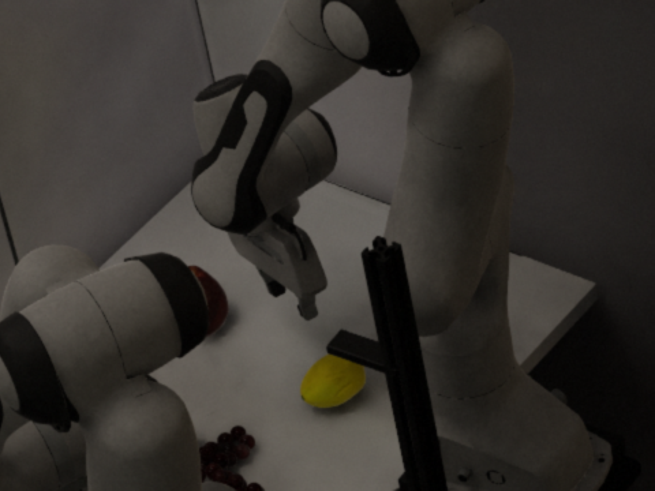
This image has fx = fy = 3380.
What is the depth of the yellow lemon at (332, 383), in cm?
410.4
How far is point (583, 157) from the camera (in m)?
4.03
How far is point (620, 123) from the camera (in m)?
3.94
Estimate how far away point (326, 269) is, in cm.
427.1
